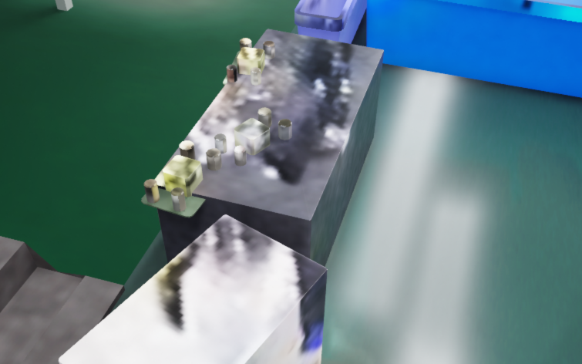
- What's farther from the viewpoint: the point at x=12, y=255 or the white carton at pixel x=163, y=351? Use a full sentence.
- Between the point at x=12, y=255 and the white carton at pixel x=163, y=351, the object deeper in the scene is the point at x=12, y=255.
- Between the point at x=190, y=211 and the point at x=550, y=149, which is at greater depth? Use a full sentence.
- For the point at x=190, y=211 versus the point at x=550, y=149, the deeper object is the point at x=550, y=149.
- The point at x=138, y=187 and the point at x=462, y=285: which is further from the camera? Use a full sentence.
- Between the point at x=462, y=285 and the point at x=138, y=187, the one that lies farther from the camera is the point at x=138, y=187.
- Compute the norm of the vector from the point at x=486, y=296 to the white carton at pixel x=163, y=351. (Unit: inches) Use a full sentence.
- The white carton at pixel x=163, y=351 lies at a distance from the point at x=486, y=296 of about 12.0 inches.
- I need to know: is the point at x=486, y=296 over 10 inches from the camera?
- Yes.
